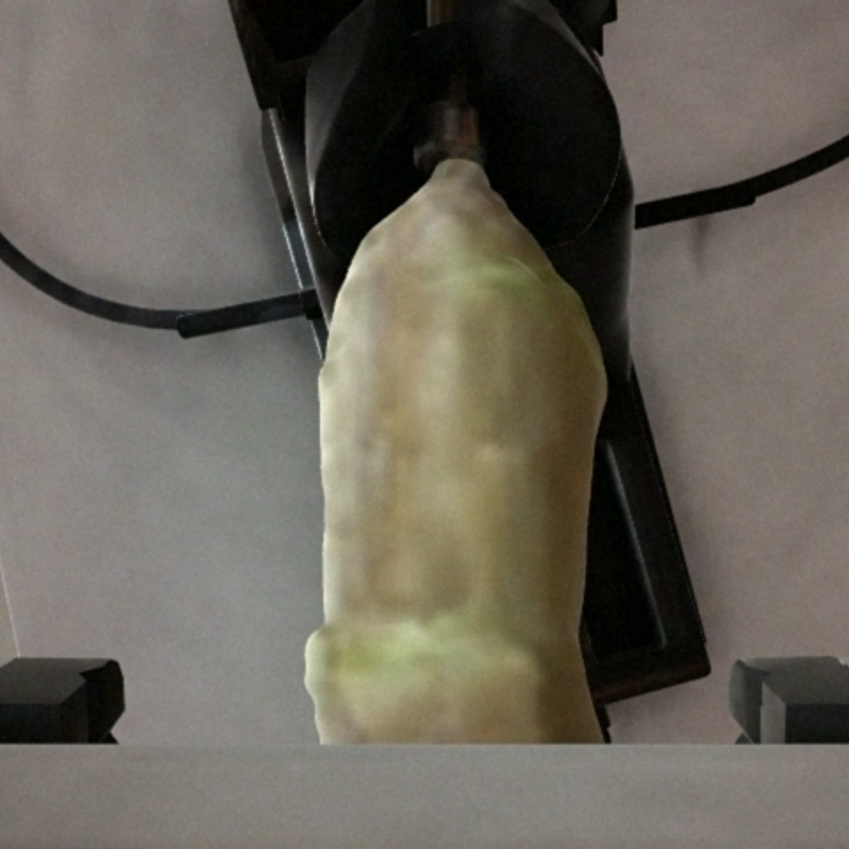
**Question:** In the wrist camera image, does the gripper need to move up or down to point straight at the pale lumpy handle at <439, 446>?
**Answer:** up

**Question:** Horizontal alignment with point <305, 404> requires moving which way, left or right?
**Answer:** left

**Question:** Does point <135, 126> appear on the right-hand side relative to the gripper? True or false?
**Answer:** False.

